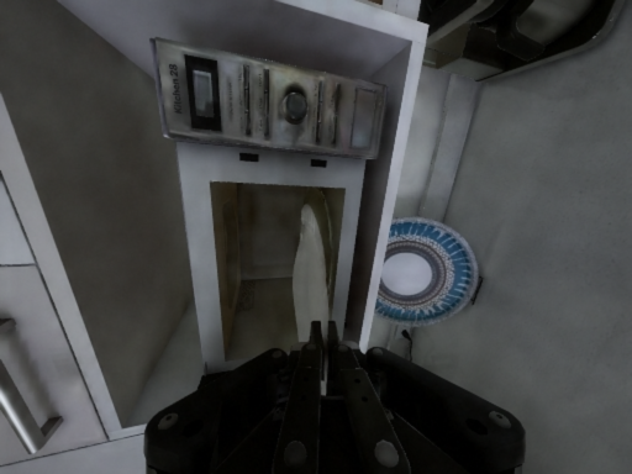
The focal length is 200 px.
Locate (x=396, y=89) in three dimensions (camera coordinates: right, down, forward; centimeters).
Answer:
(10.6, -19.3, 25.9)

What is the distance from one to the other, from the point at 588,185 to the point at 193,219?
0.785 metres

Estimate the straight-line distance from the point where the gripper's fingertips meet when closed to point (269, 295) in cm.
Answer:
42.9

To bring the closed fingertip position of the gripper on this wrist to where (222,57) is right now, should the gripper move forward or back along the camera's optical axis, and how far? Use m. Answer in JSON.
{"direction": "forward", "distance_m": 0.049}

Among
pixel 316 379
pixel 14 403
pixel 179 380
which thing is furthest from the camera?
pixel 179 380

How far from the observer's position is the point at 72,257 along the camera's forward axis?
0.225 metres

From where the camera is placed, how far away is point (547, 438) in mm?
500

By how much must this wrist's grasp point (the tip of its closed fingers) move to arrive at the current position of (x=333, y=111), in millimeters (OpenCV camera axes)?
(16, -231, 91)

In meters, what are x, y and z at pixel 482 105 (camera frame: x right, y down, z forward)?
(0.536, -0.425, 0.638)

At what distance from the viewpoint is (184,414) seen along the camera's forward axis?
0.069 m

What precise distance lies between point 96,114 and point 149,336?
37.1 centimetres

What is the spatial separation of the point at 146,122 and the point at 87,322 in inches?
13.68

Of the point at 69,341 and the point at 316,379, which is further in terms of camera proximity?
the point at 69,341

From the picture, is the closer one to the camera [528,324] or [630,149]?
[630,149]

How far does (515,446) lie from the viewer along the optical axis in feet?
0.198

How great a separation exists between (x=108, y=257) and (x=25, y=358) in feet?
0.442

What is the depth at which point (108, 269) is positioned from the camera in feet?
0.908

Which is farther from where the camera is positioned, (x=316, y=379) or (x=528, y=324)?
(x=528, y=324)

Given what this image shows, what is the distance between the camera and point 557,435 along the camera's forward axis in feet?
1.583

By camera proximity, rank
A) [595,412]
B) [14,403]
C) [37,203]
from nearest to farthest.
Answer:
[37,203] → [14,403] → [595,412]

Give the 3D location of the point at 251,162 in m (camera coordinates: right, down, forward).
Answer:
(-0.087, -0.100, 0.265)

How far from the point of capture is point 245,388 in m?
0.085

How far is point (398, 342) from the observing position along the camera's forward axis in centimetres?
95.4

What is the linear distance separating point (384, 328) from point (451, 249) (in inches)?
19.37

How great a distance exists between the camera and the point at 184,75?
200mm

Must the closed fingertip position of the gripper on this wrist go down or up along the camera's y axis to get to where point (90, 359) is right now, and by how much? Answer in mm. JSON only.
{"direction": "down", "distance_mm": 83}

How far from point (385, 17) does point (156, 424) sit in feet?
1.188
